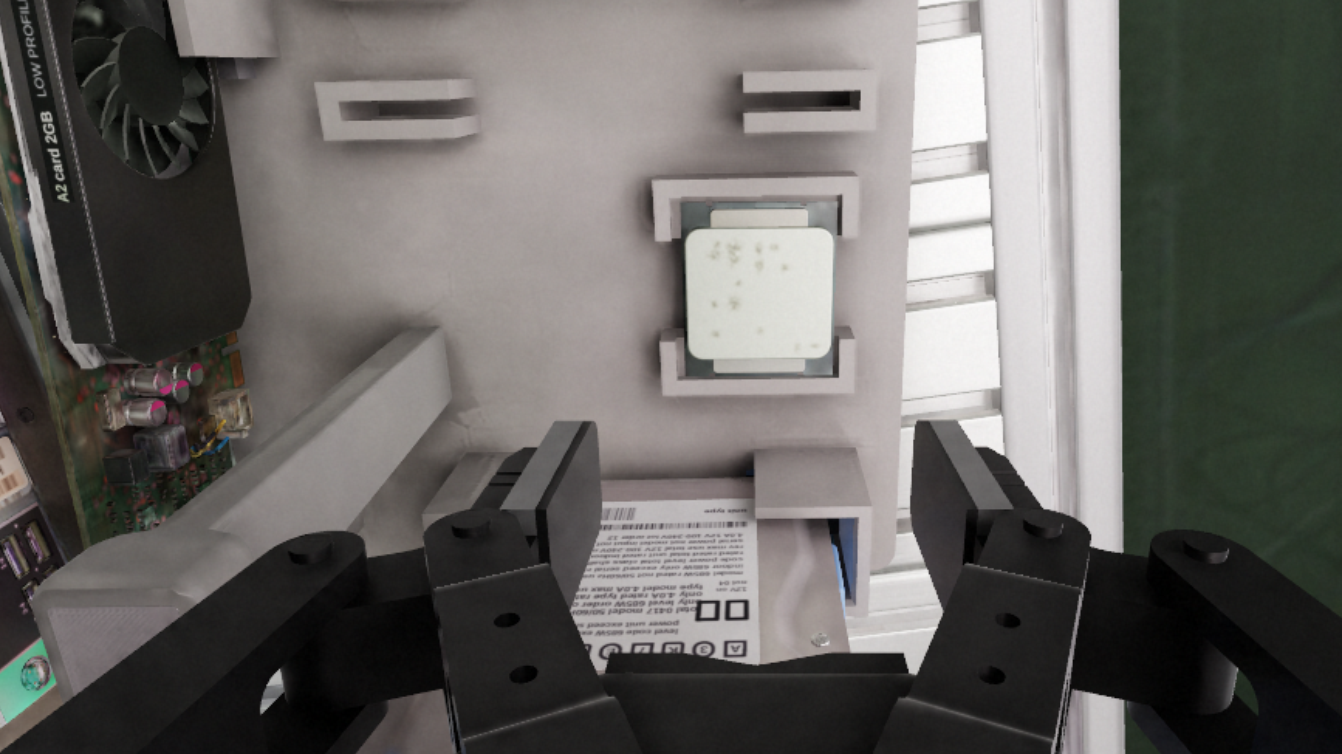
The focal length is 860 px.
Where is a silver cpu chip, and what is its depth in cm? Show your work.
Position in the image: (757, 293)
Edges: (758, 201), (758, 376)
Size in the image = 376 - 201 = 175 px
Actual size ≈ 5.2 cm
Depth = focal length * actual size / size in the image = 860 * 5.2 / 175 = 25.6 cm
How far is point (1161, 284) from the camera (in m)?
1.124
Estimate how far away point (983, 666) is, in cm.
7.7
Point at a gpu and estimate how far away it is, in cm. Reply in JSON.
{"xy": [54, 115], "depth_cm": 17.6}
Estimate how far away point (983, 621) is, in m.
0.084
